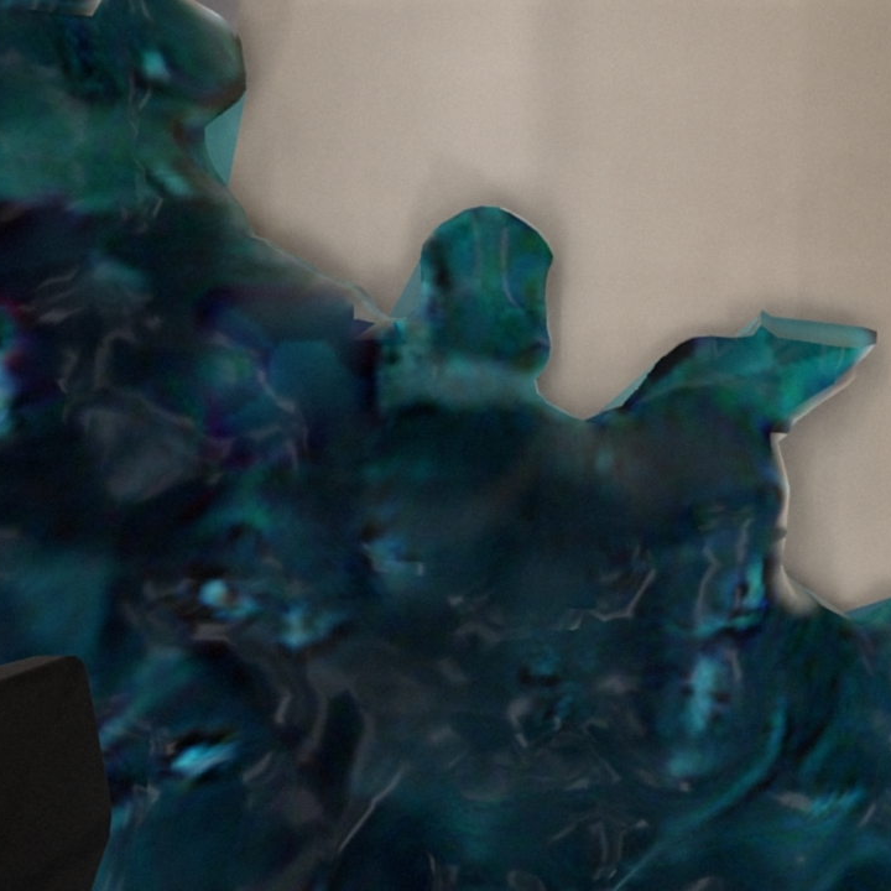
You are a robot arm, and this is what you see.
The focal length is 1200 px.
> what move, relative to the hand itself, reaches the surface at (783,878)
Measure in m. Leave out the unit. Count right and down and forward as positive.
0.020, 0.072, 0.069
> In 3D, how far are the fingertips from the surface at (537,410) in m? Leave out the unit.
0.096
